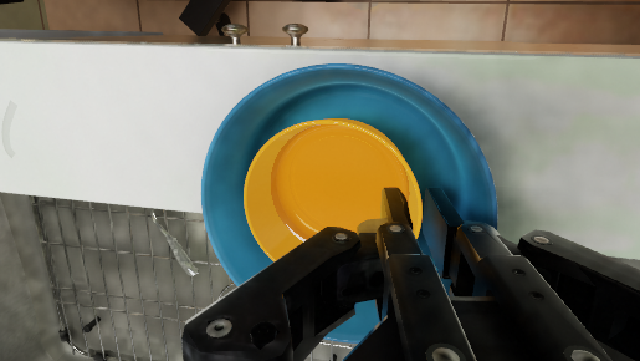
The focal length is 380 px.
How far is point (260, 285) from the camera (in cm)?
9.3
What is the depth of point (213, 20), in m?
0.972
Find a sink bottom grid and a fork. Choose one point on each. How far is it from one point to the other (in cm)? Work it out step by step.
Sink bottom grid: at (66, 335), depth: about 58.3 cm
Fork: at (188, 263), depth: about 49.0 cm
Offset across the image: about 26.2 cm
Depth offset = 58.3 - 49.0 = 9.3 cm
Distance = sqrt(offset across the image^2 + depth offset^2) = sqrt(26.2^2 + 9.3^2) = 27.8 cm
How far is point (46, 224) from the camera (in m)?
0.543
